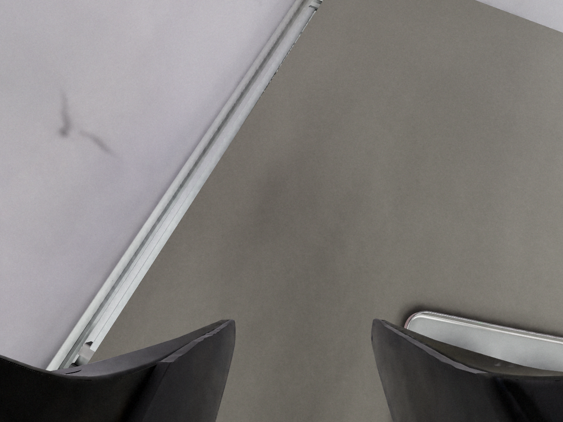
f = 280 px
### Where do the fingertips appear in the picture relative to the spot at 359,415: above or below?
Above.

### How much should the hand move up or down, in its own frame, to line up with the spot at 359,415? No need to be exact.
Down: 8 inches.

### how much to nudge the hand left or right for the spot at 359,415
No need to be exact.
Right: 2 inches.

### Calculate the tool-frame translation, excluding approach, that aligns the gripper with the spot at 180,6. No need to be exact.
Left: 4 inches / up: 6 inches.

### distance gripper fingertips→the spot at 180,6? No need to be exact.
11 inches.

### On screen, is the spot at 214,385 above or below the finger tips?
Below.

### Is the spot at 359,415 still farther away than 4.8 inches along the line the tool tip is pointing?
No.

